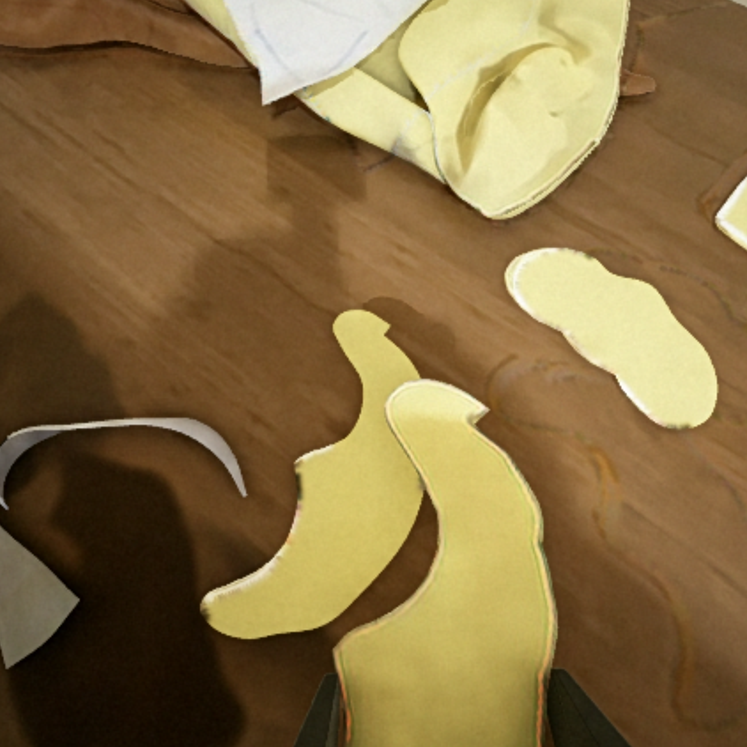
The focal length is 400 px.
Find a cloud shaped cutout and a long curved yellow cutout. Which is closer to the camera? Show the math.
Cloud shaped cutout: at (567, 285), depth: about 18.9 cm
Long curved yellow cutout: at (358, 500), depth: about 16.1 cm
Comparison: 16.1 < 18.9
Answer: long curved yellow cutout
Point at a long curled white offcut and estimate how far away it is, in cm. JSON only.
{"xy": [195, 431], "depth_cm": 16.6}
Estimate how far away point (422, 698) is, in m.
0.099
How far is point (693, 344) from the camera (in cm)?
18.1
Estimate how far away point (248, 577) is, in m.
0.152
